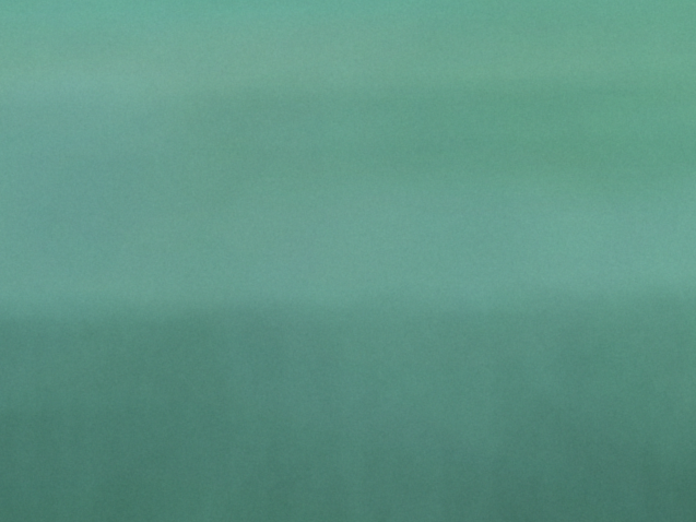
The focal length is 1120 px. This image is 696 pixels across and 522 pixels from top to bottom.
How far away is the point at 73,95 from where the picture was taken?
5.02 inches

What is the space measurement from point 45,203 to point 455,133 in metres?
0.045

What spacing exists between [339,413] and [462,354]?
0.014 m

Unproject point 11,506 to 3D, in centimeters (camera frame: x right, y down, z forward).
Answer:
(-3.3, 2.4, 11.2)

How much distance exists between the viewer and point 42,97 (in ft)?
0.419

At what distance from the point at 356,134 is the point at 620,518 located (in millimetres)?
49

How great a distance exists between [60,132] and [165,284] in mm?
22

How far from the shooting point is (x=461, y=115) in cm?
12.3

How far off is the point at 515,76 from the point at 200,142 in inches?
1.40

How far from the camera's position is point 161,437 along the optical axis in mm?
113

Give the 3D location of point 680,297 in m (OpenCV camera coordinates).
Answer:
(0.034, 0.004, 0.114)

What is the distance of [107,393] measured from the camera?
0.115 metres

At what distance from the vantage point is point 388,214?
0.392 feet

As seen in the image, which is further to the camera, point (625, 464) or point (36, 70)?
point (36, 70)

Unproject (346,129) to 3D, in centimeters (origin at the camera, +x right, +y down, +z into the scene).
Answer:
(0.0, -1.5, 12.3)

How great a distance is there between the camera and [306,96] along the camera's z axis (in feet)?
0.410

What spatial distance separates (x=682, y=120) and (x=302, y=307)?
0.151 feet

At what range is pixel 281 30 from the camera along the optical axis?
128 mm

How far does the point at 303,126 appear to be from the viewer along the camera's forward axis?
12.4 centimetres
